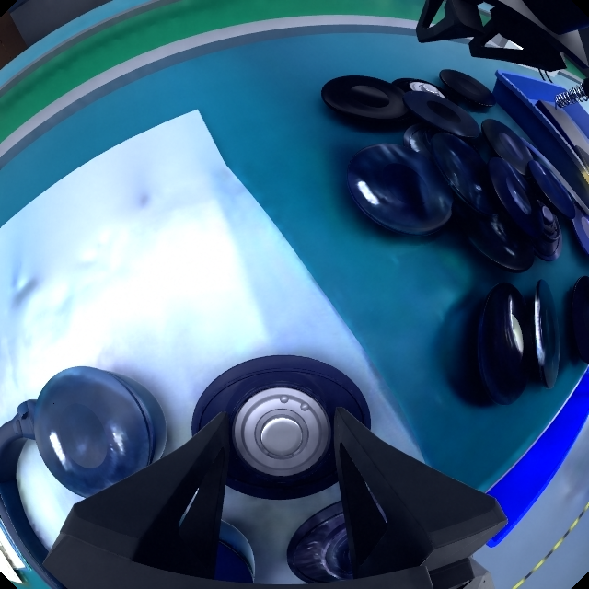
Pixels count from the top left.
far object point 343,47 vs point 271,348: point 343,47
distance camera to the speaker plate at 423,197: 151 mm
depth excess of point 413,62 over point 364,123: 46 mm
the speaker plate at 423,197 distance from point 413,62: 243 mm
